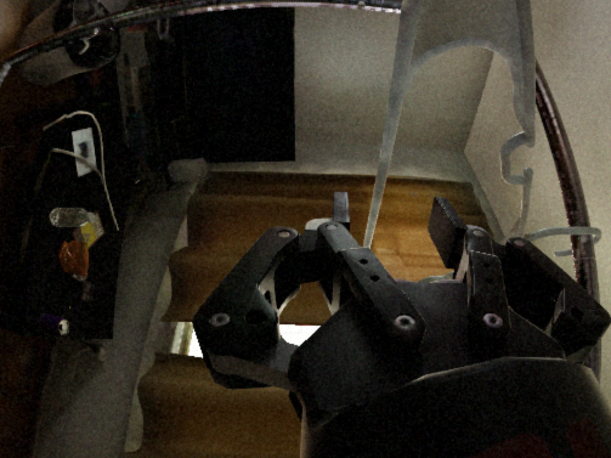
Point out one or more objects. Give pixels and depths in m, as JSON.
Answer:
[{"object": "clothes rack", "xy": [105, 21], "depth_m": 0.309}, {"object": "orange snack bag", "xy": [78, 255], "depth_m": 0.941}, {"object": "white paper card", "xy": [85, 142], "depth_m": 1.044}, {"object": "purple soda can", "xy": [60, 327], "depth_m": 0.785}, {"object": "white coat hanger", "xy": [456, 10], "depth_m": 0.081}, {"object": "clear water bottle", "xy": [72, 216], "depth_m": 0.865}]

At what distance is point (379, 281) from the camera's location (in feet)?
0.29

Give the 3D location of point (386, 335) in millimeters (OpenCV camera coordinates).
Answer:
(20, 26, 73)

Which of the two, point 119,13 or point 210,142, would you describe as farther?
point 210,142

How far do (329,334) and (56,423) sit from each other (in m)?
1.75

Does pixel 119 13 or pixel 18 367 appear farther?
pixel 18 367

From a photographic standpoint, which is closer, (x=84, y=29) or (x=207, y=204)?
(x=84, y=29)

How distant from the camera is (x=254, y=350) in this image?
8.1 cm

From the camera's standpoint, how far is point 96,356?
127.0cm

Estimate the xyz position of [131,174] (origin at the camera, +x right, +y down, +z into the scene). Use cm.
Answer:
(-86.9, -28.2, 143.1)

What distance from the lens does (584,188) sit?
3.771 feet

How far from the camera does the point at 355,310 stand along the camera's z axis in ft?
0.29

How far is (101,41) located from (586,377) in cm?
180.6

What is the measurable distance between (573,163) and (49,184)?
1.32m

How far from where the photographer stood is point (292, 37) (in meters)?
1.45

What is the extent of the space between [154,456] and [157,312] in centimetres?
69.8

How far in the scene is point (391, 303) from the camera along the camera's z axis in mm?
81

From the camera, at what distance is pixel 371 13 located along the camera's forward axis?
1626 millimetres
